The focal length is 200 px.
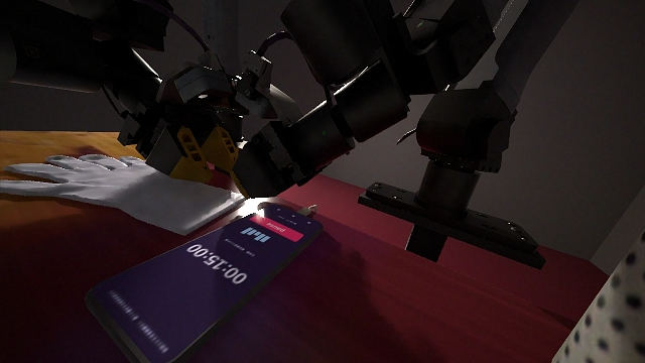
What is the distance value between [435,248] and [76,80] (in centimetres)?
45.8

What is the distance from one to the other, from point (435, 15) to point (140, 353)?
11.06 inches

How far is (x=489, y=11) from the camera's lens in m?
0.165

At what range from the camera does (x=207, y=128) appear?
27.4 centimetres

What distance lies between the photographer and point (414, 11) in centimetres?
19.5

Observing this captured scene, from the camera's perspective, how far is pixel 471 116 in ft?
0.657

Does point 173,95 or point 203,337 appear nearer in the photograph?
point 203,337

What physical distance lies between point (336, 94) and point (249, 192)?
0.131m

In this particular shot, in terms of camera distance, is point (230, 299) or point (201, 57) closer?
point (230, 299)

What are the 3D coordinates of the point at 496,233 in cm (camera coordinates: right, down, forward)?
(20.0, 6.0, 22.5)

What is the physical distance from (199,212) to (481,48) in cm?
29.1

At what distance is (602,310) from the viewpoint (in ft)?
0.301

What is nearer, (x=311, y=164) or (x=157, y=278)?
(x=157, y=278)

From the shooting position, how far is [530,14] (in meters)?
0.195

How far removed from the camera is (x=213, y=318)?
0.105m

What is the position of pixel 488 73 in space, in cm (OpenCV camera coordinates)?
(17.5, -11.4, 20.6)

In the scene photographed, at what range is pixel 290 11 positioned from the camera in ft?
0.438
